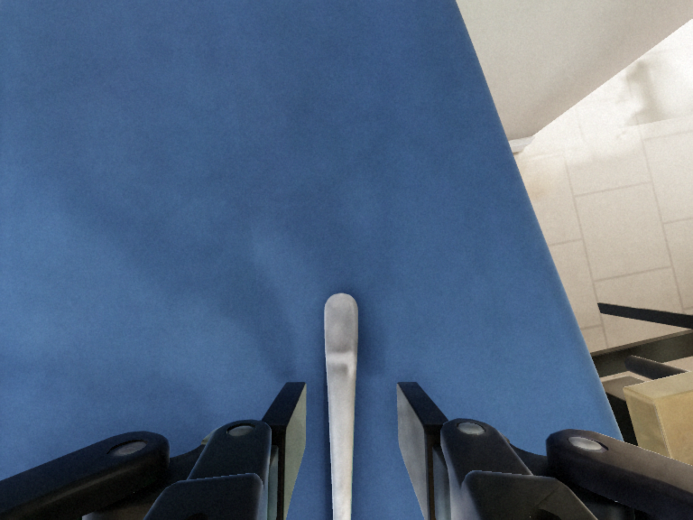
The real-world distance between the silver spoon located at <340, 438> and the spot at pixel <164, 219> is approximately 0.114 meters.
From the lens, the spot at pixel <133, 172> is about 0.118 meters away.
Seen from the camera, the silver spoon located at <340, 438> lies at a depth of 0.109 meters.
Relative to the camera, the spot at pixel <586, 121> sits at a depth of 1.048 meters.
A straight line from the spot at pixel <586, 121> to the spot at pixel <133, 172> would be 1.439 meters long.
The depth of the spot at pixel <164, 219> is 0.118 meters.
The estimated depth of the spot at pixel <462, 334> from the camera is 0.122 meters.
